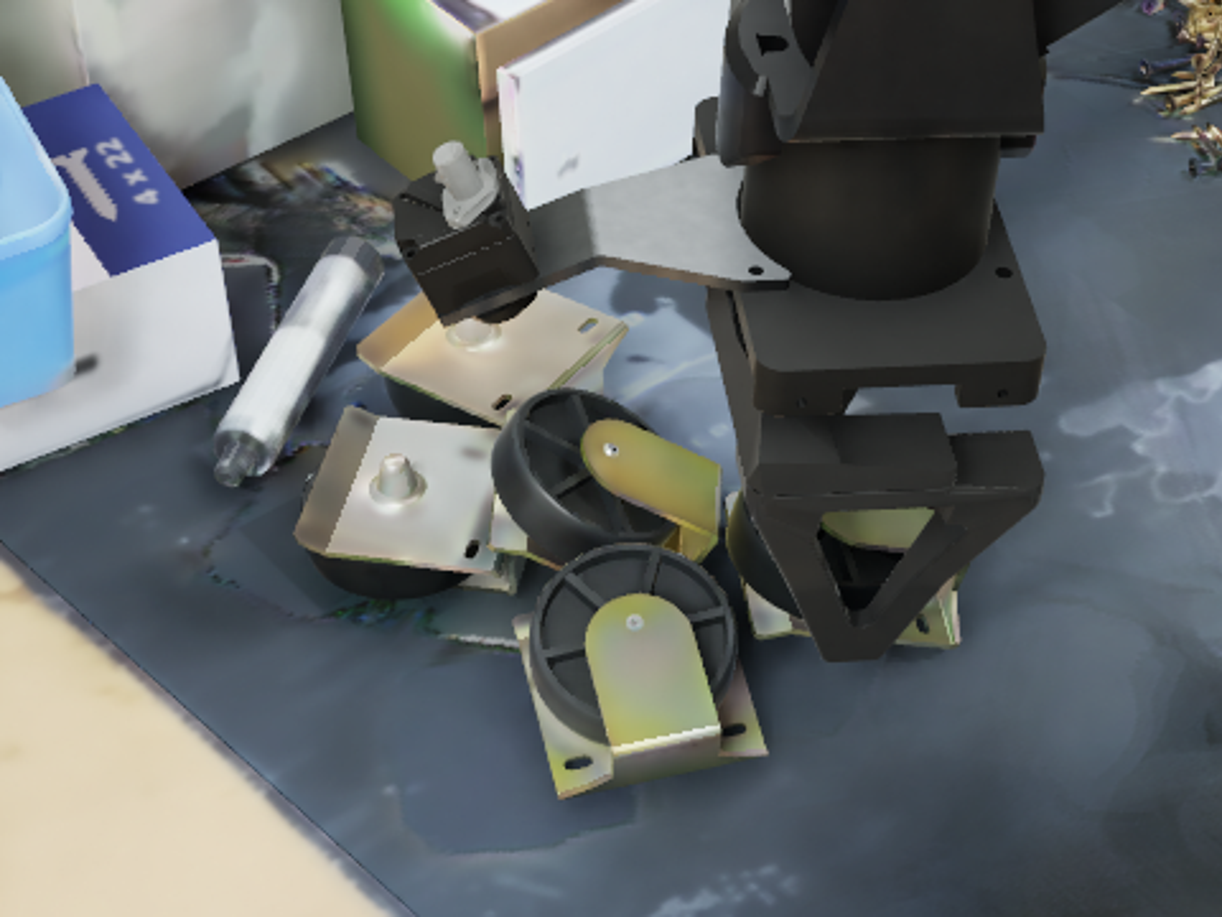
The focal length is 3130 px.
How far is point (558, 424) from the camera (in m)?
0.788
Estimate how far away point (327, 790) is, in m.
0.744
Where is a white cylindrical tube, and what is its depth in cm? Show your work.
Position in the image: (271, 411)
Edge pixels: (249, 376), (305, 409)
Span in pixels = √((305 - 249)² + (409 - 376)²) = 65 px
True span ≈ 1.7 cm
Distance = focal length · true span / span in pixels = 3130 · 1.7 / 65 = 81.9 cm
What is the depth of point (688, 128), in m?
0.903
